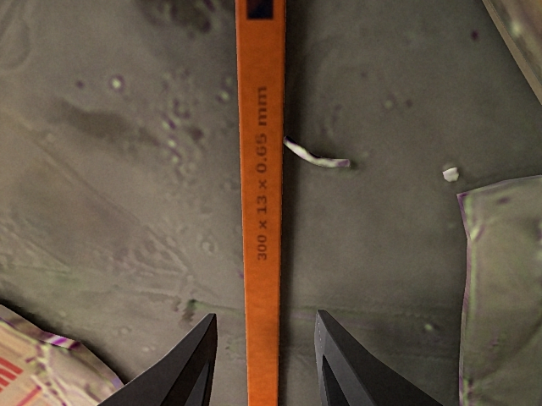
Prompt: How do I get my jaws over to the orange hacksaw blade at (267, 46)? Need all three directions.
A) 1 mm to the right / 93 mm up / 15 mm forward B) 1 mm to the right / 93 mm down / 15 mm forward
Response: A

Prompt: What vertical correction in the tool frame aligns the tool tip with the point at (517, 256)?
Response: 19 mm up

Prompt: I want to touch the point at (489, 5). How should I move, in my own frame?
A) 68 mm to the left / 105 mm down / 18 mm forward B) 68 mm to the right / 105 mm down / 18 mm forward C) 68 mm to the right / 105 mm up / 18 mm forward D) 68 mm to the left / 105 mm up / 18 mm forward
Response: C

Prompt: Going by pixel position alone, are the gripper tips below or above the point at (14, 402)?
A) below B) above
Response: B

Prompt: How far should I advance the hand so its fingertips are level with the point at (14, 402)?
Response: 14 mm

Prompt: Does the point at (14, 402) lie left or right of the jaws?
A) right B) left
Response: B

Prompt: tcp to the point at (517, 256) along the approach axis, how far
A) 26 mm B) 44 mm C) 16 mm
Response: C

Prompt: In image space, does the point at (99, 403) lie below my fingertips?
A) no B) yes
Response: B

